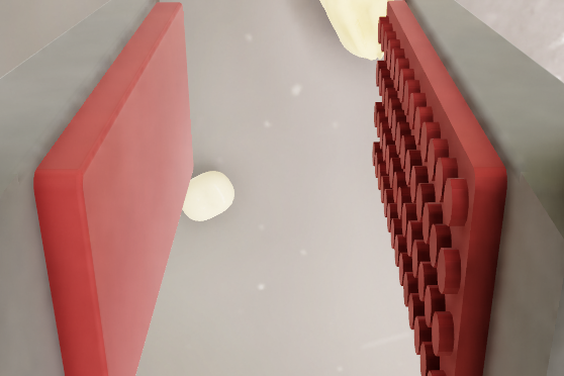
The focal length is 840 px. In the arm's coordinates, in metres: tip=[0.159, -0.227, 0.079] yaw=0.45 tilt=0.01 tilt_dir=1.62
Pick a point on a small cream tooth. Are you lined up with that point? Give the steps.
Small cream tooth: at (210, 192)
Where the gripper would land: (283, 28)
Error right in the picture ~ -0.013 m
Error up in the picture ~ -0.026 m
Picture right, in the arm's axes = (cos(yaw), sin(yaw)) = (cos(0.45), sin(0.45)) = (0.900, 0.435)
Picture up, in the arm's axes = (-sin(yaw), cos(yaw)) = (-0.435, 0.900)
Move = error right * picture right + error up * picture up = -0.013 * (0.900, 0.435) + (-0.026) * (-0.435, 0.900) = (0.000, -0.029) m
Target = tip + move = (0.159, -0.227) + (0.000, -0.029) = (0.159, -0.256) m
Length of the move = sqrt(0.000**2 + (-0.029)**2) = 0.029 m
Lined up (within 0.02 m)? 0.029 >= 0.02, so no
